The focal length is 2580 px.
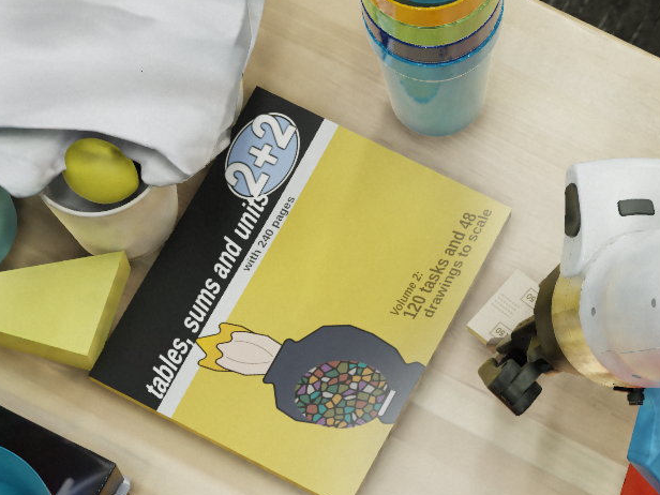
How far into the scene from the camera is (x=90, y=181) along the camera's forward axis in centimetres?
159.5

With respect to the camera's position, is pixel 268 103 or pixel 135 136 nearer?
pixel 135 136

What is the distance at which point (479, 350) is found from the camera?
1674 mm

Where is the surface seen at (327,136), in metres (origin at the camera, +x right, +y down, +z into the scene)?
(-0.002, -0.074, 1.717)

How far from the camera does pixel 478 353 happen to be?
1674 millimetres

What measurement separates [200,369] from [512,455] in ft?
0.685

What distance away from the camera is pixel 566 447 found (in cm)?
164.9

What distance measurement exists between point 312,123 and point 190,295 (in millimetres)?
142

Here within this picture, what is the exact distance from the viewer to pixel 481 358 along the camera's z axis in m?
1.672

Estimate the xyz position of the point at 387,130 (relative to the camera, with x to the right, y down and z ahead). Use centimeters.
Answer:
(3.8, -7.8, 173.0)

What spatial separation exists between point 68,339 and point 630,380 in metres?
0.407

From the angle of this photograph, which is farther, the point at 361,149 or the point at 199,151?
the point at 361,149

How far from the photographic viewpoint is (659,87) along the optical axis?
1.727 m

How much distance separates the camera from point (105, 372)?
1.675 metres

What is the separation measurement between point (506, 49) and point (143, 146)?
282mm

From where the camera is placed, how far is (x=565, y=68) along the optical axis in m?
1.736

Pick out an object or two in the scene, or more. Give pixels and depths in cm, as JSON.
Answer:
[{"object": "yellow triangular block", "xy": [14, 309], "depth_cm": 166.5}, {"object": "yellow book", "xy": [317, 377], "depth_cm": 166.3}, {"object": "blue plastic tumbler", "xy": [452, 109], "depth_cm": 167.3}]
